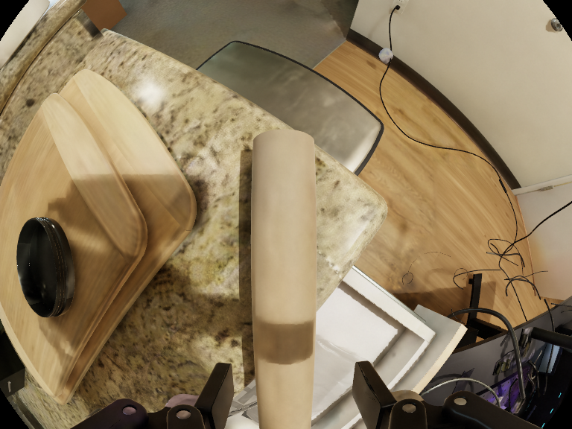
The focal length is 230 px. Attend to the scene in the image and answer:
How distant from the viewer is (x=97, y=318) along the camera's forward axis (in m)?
0.146

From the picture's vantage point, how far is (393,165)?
1077 mm

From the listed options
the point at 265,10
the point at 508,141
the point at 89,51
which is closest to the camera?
the point at 89,51

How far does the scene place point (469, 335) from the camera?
31.64 inches

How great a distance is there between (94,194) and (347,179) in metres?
0.220

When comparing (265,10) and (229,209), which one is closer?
(229,209)

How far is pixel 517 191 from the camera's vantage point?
3.400 feet

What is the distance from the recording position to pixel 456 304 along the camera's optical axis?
1.009 meters

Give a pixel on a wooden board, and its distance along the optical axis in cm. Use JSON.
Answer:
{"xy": [89, 92], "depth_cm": 17.9}

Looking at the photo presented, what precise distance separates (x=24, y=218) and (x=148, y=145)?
0.201 m

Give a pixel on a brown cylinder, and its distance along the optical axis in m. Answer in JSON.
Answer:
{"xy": [286, 205], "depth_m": 0.139}

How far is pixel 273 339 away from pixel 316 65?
4.520 feet

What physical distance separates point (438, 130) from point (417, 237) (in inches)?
26.21

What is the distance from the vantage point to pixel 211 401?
61mm

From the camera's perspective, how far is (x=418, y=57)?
0.937 metres

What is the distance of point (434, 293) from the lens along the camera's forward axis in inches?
39.96

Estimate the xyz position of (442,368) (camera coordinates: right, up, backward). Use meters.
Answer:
(0.281, -0.276, -0.281)

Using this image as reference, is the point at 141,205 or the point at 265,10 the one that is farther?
the point at 265,10

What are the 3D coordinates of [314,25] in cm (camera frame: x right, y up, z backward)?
(19.1, 126.0, -117.0)
